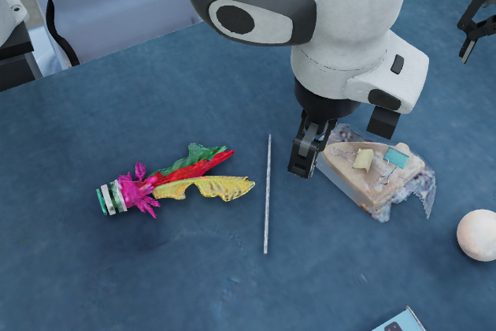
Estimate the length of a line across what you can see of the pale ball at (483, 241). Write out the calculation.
Physical size ≈ 6.2 cm
Edge pixels: (483, 209), (483, 260)
Apparent size = 260 − 209 = 51 px
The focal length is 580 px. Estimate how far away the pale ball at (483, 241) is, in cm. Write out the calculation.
Depth = focal length × physical size / apparent size = 580 × 6.2 / 51 = 70.5 cm
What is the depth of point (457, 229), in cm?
76.0
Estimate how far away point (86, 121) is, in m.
0.81
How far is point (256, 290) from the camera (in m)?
0.70
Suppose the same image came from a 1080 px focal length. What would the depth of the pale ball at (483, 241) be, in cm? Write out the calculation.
Depth = focal length × physical size / apparent size = 1080 × 6.2 / 51 = 131.3 cm
